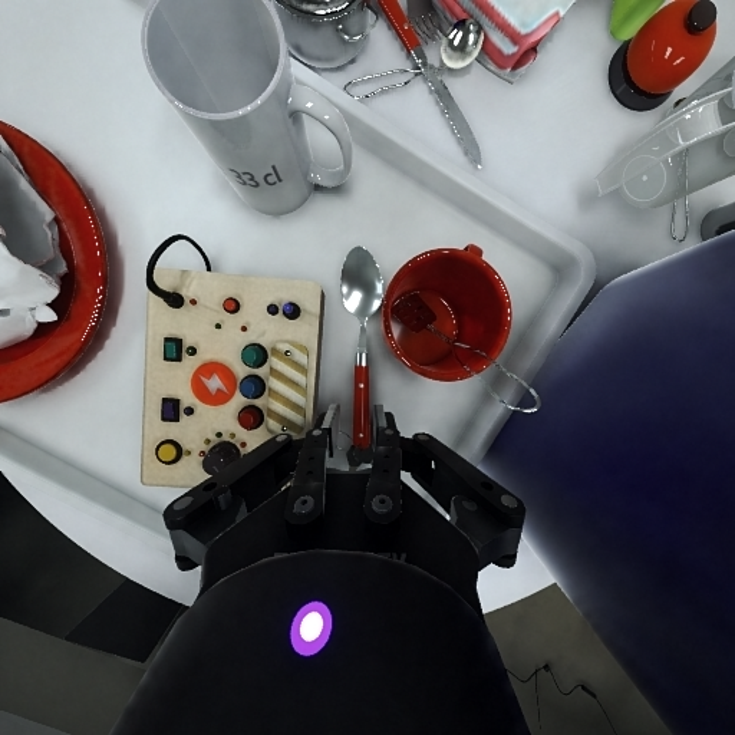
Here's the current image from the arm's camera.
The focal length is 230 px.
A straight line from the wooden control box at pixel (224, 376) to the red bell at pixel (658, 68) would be 48.2cm long.
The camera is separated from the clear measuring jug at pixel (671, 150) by 17.6cm.
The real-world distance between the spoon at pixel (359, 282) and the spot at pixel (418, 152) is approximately 12.4cm.
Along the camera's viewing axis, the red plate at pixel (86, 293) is 21.0cm out.
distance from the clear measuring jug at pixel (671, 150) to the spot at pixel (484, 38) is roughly 19.3cm
